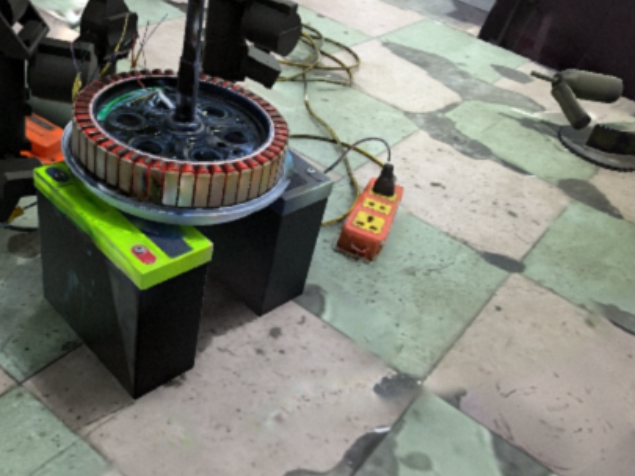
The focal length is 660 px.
Report the depth value at the orange power strip @ (367, 218). In centimetres, please. Reply in plain English. -> I'd estimate 91.9 cm.
What's the depth to the green-topped black battery @ (146, 271) in centimetres? Reply in plain English. -> The green-topped black battery @ (146, 271) sits about 54.6 cm away.
distance camera the motor stator @ (221, 130)
In centimetres, please. Reply in plain English. -> About 66.7 cm.
From the motor stator @ (221, 130), how far is the orange power strip @ (367, 218) in centimetres? Reply in plain English. -> Somewhere around 31.3 cm.
Can you estimate how far the yellow extension cord @ (292, 79) is from the green-topped black battery @ (146, 271) in centimetres? Reply in plain English. -> 82.9 cm
Find the distance between the yellow extension cord @ (292, 79) and the camera. In centimetres, please. Reply in plain English. -> It's roughly 129.8 cm from the lens.
Distance of the spot at (474, 423) from the lens in centimetres? Reply in plain English. -> Close to 71.7 cm.
